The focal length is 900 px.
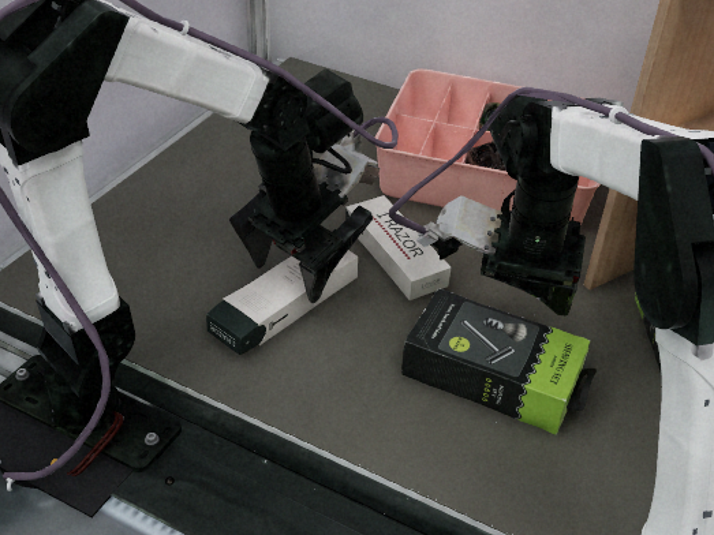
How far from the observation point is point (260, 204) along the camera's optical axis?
1.022 metres

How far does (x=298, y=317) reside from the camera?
3.520 ft

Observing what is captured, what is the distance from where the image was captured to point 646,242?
0.605 metres

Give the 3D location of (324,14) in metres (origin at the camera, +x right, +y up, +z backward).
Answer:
(-0.054, 0.419, -1.492)

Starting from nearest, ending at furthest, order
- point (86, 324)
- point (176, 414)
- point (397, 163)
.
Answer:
point (86, 324) < point (176, 414) < point (397, 163)

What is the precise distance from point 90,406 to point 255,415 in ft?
0.554

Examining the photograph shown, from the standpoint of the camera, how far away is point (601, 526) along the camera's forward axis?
0.871 m

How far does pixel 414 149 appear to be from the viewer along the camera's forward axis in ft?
4.368

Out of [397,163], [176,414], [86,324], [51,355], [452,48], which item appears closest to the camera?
[86,324]

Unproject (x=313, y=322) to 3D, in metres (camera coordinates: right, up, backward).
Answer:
(-0.052, -0.066, -1.072)

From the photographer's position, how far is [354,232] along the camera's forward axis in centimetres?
100.9

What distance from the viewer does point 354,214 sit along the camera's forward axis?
1022 mm

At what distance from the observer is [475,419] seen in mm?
967

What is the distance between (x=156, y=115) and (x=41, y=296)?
1.994 ft

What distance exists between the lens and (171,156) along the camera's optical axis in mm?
1326

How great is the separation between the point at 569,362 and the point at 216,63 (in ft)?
1.578

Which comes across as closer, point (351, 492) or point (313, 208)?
point (351, 492)

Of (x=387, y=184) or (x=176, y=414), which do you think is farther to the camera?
(x=387, y=184)

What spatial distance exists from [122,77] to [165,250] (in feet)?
1.475

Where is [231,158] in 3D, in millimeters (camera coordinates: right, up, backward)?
(-184, 159, -1327)

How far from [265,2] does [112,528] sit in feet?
3.171

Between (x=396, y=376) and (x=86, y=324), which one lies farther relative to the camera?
(x=396, y=376)

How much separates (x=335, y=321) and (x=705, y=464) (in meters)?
0.532
